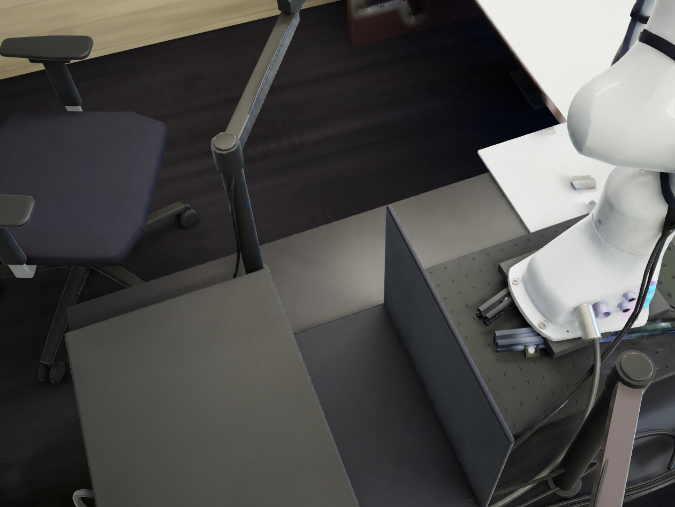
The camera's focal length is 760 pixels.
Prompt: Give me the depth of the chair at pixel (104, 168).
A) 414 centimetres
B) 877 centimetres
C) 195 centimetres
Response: C) 195 centimetres

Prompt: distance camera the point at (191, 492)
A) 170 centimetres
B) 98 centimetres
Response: B) 98 centimetres

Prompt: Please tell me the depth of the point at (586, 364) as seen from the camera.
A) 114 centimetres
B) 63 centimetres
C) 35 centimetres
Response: A) 114 centimetres

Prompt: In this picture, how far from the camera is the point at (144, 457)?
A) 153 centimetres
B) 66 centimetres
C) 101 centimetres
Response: C) 101 centimetres

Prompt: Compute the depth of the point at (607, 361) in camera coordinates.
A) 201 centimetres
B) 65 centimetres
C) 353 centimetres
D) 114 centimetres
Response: D) 114 centimetres

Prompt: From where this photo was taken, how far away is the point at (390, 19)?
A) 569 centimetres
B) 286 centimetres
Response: B) 286 centimetres

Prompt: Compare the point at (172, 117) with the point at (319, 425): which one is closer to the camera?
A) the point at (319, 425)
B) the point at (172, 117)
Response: A) the point at (319, 425)

